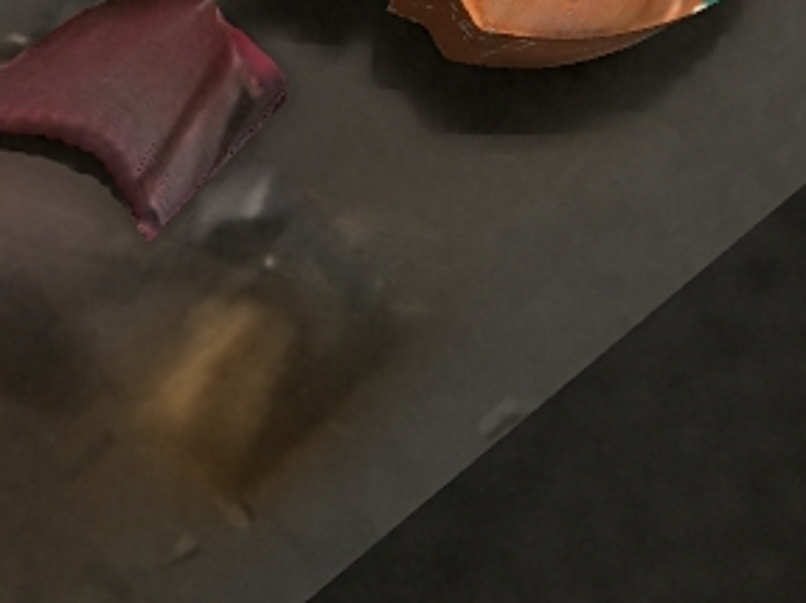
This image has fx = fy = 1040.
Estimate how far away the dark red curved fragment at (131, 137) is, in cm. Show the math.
Actual size ≈ 15.7 cm
Edge pixels: (39, 42), (189, 198)
Apparent size = √((189 - 39)² + (198 - 42)²) = 216 px
Depth = focal length × actual size / apparent size = 1040 × 15.7 / 216 = 75.6 cm
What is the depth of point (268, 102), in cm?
78.5
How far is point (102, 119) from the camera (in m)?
0.75
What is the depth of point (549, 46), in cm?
73.5
